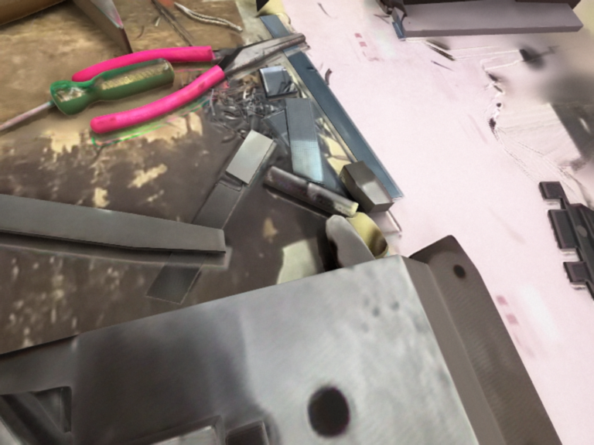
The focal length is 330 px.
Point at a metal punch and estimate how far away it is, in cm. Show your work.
Pixel: (292, 183)
Opposite edges: (265, 173), (354, 213)
Size in the image = sqrt((354 - 265)^2 + (213 - 173)^2) = 98 px
Real size: about 7.2 cm
Depth = focal length * real size / size in the image = 330 * 7.2 / 98 = 24.2 cm
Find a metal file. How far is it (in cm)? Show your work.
Pixel: (102, 226)
Opposite edges: (109, 246), (114, 210)
Size in the image = sqrt((114 - 109)^2 + (246 - 210)^2) = 36 px
Real size: about 2.4 cm
Depth = focal length * real size / size in the image = 330 * 2.4 / 36 = 22.0 cm
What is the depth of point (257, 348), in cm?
13.8
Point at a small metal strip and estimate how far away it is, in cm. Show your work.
Pixel: (252, 154)
Opposite edges: (239, 149), (260, 162)
Size in the image = sqrt((260 - 239)^2 + (162 - 149)^2) = 25 px
Real size: about 2.1 cm
Depth = focal length * real size / size in the image = 330 * 2.1 / 25 = 27.7 cm
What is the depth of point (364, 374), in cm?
13.9
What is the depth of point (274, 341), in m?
0.140
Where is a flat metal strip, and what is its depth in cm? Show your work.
Pixel: (302, 126)
Opposite edges: (290, 144), (317, 139)
Size in the image = sqrt((317 - 290)^2 + (144 - 139)^2) = 27 px
Real size: about 2.4 cm
Depth = focal length * real size / size in the image = 330 * 2.4 / 27 = 29.3 cm
